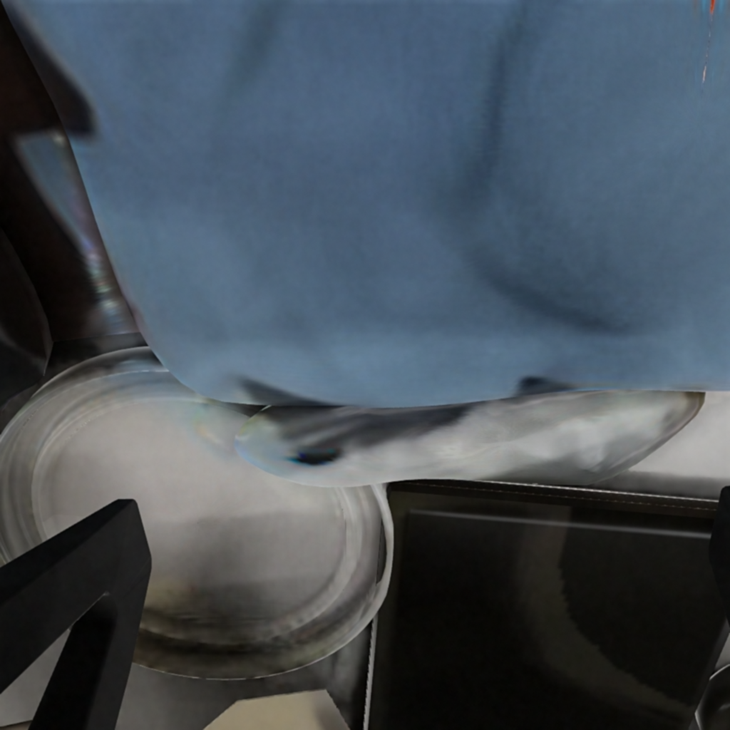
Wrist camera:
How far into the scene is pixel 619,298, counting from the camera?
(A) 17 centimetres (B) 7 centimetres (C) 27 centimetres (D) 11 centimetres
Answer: D
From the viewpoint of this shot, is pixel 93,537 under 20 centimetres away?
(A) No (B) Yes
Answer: B
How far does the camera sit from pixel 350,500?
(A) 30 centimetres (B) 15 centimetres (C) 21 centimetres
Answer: B
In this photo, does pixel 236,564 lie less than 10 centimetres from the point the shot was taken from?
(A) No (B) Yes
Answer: A
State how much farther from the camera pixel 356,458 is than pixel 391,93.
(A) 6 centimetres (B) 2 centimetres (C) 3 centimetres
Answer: C
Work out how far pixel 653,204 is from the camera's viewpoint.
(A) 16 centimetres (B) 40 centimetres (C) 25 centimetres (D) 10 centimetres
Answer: D
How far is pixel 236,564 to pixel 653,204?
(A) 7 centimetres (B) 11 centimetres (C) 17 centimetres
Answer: B
